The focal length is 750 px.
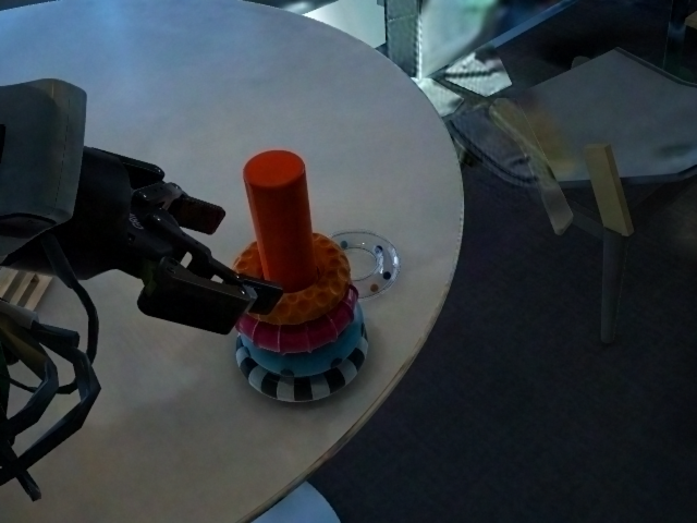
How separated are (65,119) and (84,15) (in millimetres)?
834

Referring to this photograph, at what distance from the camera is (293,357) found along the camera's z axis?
0.554m

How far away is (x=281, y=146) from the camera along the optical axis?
82.6 cm

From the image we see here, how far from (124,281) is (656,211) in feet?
4.570

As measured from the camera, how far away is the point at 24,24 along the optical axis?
1067 mm

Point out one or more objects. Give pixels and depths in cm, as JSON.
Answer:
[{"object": "orange ring toss post", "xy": [276, 221], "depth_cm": 48.9}, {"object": "armchair", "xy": [537, 156], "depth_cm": 167.9}, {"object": "clear ring", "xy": [349, 240], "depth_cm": 68.7}]

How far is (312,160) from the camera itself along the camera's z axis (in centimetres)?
80.4

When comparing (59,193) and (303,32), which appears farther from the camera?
(303,32)

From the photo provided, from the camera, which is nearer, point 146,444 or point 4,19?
point 146,444

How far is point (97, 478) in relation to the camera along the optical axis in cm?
55.0

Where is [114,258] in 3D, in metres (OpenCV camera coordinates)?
(-0.129, -0.002, 0.415)

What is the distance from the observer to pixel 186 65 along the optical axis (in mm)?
960

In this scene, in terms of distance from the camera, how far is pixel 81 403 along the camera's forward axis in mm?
180

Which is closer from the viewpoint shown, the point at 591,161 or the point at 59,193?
the point at 59,193

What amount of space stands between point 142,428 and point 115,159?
241mm

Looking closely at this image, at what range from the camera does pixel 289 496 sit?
1.669 m

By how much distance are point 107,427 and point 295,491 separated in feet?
3.812

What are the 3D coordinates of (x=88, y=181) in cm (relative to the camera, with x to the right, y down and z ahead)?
(-13.7, -4.2, 39.6)
